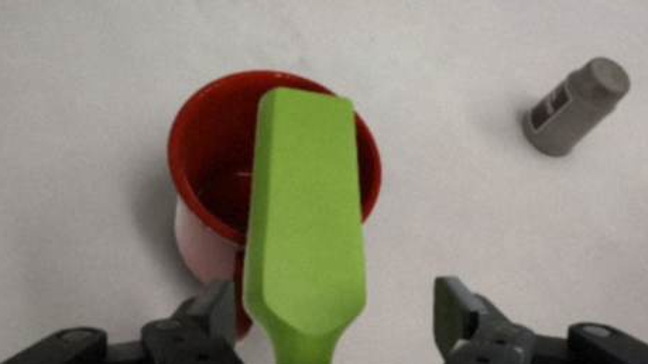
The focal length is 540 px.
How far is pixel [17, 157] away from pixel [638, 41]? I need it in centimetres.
52.0
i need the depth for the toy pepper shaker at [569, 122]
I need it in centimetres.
36.2
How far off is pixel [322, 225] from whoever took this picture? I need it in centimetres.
18.8
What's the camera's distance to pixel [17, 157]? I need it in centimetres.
28.3
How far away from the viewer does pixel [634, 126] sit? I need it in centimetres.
43.5
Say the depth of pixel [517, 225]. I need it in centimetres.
35.1
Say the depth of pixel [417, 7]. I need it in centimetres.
43.3
